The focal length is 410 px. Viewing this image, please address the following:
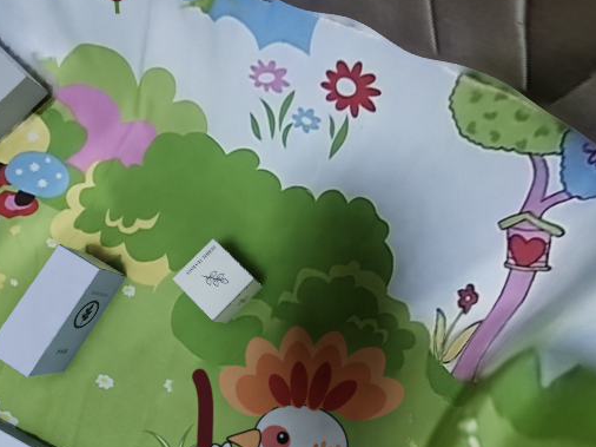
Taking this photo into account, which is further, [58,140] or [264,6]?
[58,140]

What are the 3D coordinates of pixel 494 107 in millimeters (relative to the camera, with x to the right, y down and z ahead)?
(136, -80, 286)

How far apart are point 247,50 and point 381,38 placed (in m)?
0.10

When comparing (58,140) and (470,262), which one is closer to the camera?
(470,262)

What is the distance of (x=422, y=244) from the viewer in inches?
11.51

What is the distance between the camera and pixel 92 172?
34.4cm

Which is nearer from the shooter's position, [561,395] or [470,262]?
[561,395]

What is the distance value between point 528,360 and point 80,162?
1.180 feet

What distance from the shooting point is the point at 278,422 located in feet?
0.93

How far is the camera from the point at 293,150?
0.32m

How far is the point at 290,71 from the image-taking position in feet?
1.03

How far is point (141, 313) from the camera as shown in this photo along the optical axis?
30.9cm

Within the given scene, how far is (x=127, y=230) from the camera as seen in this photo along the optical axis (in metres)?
0.33

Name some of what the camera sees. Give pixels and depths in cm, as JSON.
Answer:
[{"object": "white cube box", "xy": [226, 290], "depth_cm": 27.0}]

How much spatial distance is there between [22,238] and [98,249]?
6.3cm

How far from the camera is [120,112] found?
35.5 centimetres

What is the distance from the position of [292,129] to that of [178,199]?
109mm

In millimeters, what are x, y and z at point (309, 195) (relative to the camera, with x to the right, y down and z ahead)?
(9, -21, 315)
